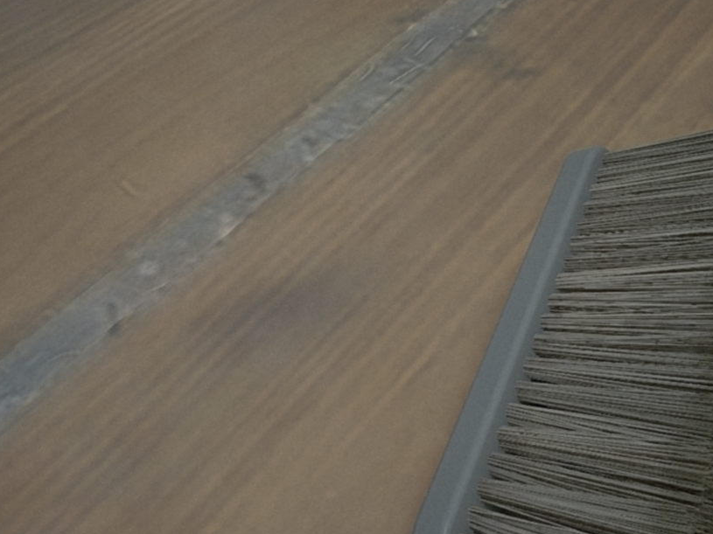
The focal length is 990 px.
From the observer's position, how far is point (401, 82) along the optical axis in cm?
31.3

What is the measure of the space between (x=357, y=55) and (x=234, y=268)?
10.2 centimetres

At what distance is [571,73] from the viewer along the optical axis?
0.310m

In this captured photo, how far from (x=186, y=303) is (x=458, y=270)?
6.9 centimetres

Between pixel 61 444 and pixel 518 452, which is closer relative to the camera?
pixel 518 452

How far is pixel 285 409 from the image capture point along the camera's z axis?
0.735 feet

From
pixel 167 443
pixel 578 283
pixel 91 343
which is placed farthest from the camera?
pixel 91 343

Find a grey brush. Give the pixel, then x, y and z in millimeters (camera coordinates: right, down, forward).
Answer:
(635, 355), at (53, 17, 185)

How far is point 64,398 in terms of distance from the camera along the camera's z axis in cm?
23.1

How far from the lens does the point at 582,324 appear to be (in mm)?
190

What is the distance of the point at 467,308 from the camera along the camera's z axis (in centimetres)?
24.2

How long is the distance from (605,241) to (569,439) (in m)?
0.049

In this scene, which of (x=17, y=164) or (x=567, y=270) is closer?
(x=567, y=270)

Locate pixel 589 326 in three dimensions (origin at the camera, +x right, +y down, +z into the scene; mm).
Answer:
(45, 12, 191)

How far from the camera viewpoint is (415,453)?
0.213m

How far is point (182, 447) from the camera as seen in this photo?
0.219 m

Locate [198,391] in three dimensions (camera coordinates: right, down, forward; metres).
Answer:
(-0.037, 0.029, 0.230)

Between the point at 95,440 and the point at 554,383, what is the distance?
103mm
